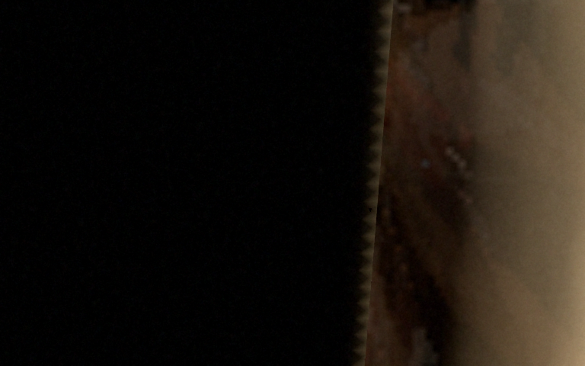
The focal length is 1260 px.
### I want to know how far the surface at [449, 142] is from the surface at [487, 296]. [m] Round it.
0.3

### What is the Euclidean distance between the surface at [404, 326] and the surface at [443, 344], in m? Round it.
0.3

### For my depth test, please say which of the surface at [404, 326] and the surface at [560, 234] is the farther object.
surface at [404, 326]

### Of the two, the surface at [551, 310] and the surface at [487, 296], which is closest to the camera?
surface at [551, 310]

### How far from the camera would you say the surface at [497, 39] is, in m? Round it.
1.7

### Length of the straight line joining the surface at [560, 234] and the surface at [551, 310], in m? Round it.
0.1

